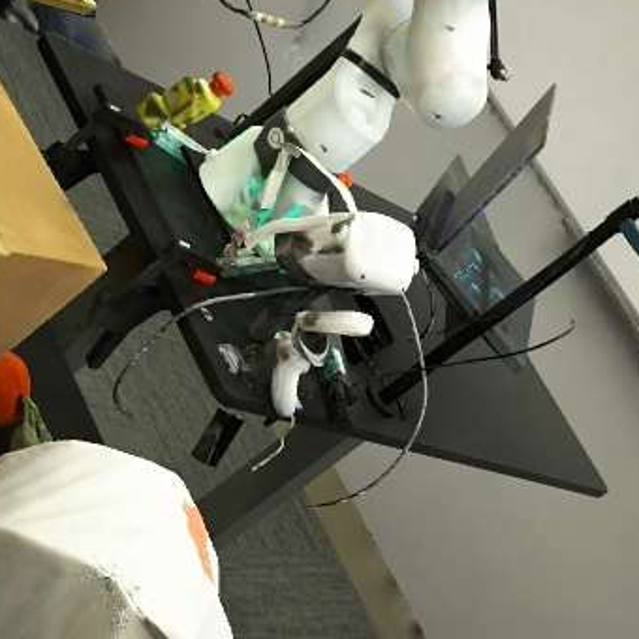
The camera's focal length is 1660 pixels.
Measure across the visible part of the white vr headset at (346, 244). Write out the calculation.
True size ≈ 22.7 cm
Edge pixels: (255, 198), (411, 277)
Apparent size = √((411 − 255)² + (277 − 198)²) = 175 px
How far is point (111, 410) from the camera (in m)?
3.582
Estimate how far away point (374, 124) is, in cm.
213.6
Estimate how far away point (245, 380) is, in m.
1.985
